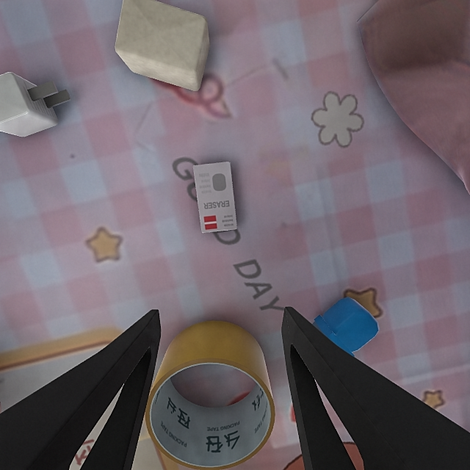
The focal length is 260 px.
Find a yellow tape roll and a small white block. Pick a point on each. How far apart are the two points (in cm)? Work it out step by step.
Yellow tape roll: at (195, 441), depth ≈ 18.3 cm
Small white block: at (214, 210), depth ≈ 17.6 cm
Difference in the image plane ≈ 16.5 cm
Depth difference = 18.3 - 17.6 = 0.7 cm
Straight-line distance = sqrt(difference in the image plane^2 + depth difference^2) = sqrt(16.5^2 + 0.7^2) = 16.5 cm
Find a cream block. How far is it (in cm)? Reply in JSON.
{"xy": [150, 33], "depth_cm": 14.2}
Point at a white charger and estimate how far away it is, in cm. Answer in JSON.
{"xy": [26, 109], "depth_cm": 14.8}
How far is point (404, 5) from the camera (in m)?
0.162
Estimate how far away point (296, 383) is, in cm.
9.1
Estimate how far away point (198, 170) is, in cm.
17.1
